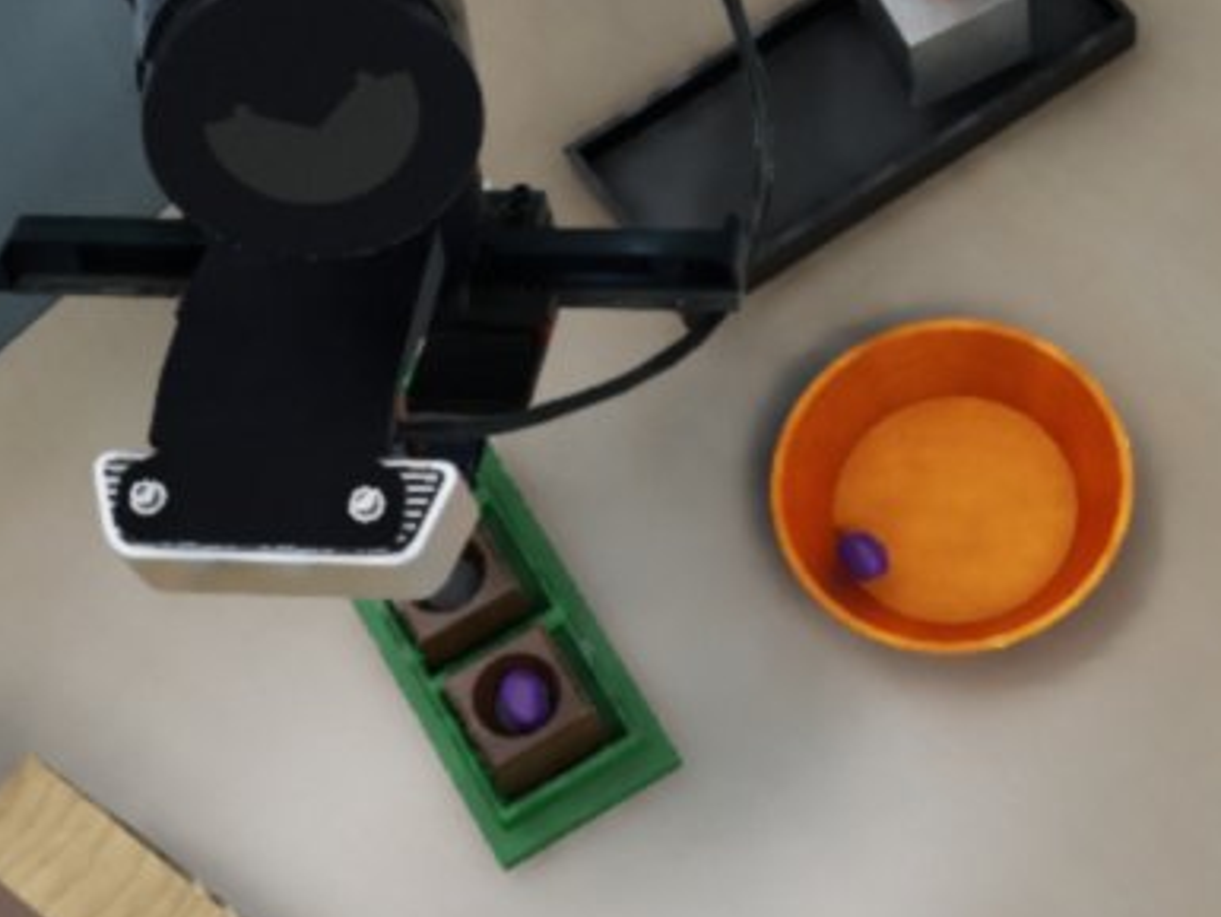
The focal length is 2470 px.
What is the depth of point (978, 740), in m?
0.649
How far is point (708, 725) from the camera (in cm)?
65.6
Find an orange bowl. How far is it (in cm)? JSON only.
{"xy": [1019, 461], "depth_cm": 67.1}
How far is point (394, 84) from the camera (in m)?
0.440
